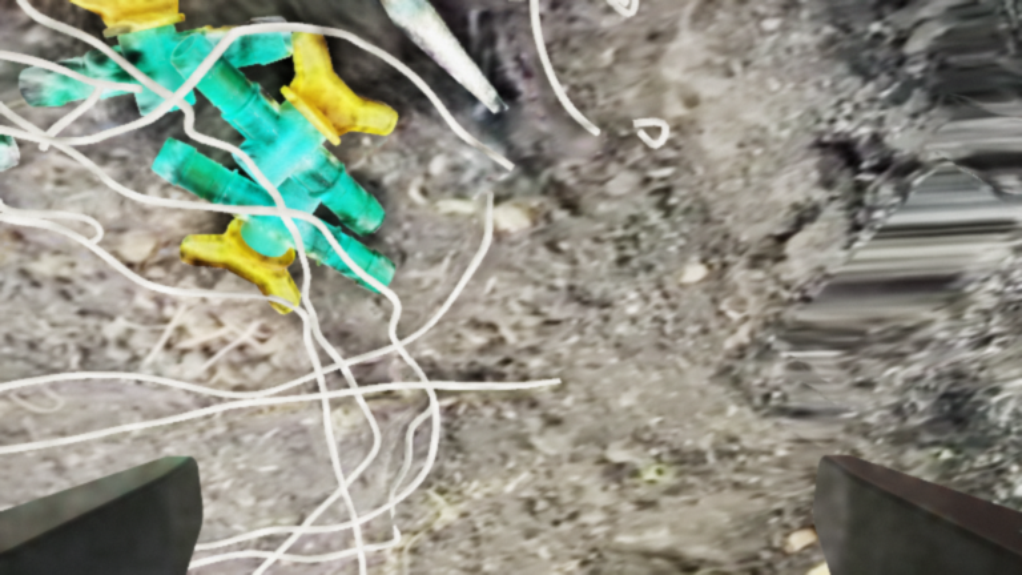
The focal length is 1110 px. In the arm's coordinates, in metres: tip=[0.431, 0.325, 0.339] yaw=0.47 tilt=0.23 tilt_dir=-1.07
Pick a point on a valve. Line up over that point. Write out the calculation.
Valve: pixel (298, 144)
Going straight down, the gripper lands: above the image
Gap right in the image ≈ -0.074 m
Gap up in the image ≈ -0.080 m
Image right, in the arm's axes = (cos(yaw), sin(yaw)) = (cos(0.47), sin(0.47)) = (0.892, 0.453)
Image up, in the arm's axes = (-sin(yaw), cos(yaw)) = (-0.453, 0.892)
Move = gap right × image right + gap up × image up = -0.074 × (0.892, 0.453) + (-0.080) × (-0.453, 0.892) = (-0.030, -0.105) m
Goal = tip + move = (0.431, 0.325) + (-0.030, -0.105) = (0.401, 0.220) m
Length of the move = √((-0.030)² + (-0.105)²) = 0.109 m
Lined up before the move (within 0.02 m)? 0.109 ≥ 0.02, so no
